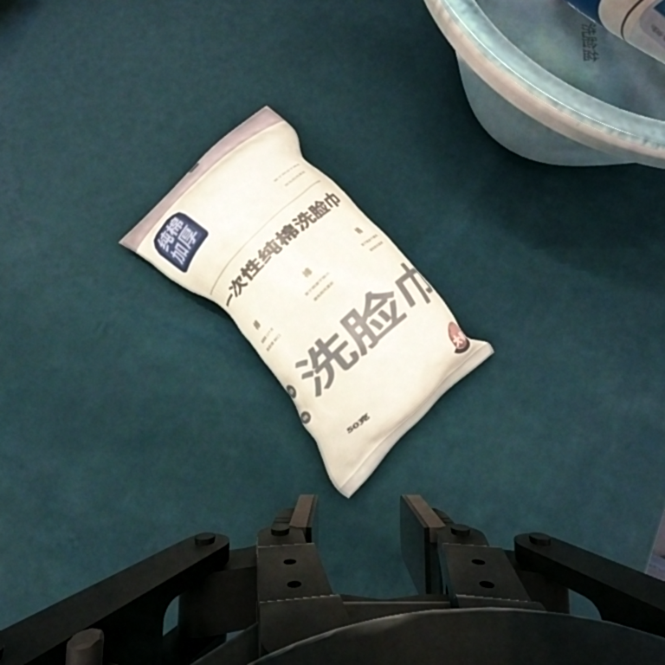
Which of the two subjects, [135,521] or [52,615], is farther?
[135,521]

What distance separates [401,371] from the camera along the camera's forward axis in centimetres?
19.6

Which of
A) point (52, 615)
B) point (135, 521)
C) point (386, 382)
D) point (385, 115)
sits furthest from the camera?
point (385, 115)

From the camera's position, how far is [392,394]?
0.639 ft

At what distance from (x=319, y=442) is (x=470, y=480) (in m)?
0.085

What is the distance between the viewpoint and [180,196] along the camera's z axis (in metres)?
0.229

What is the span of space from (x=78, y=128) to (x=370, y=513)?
0.959 feet

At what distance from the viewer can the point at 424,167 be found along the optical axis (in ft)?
0.827

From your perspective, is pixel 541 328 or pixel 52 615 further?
pixel 541 328

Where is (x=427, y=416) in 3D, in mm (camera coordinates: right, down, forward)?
(53, 46, 225)

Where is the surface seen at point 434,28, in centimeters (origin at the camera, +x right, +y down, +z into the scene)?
(6.8, -20.3, 27.1)

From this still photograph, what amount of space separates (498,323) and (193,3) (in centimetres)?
29.1

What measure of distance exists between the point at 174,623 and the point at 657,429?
0.908 ft

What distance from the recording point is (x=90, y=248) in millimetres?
242

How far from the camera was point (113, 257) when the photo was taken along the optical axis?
9.49 inches

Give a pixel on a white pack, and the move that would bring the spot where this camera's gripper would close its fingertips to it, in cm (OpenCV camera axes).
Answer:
(410, 349), offset (2.8, -6.1, 5.3)

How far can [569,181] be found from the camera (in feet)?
0.822

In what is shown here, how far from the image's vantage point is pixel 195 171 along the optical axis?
0.775ft
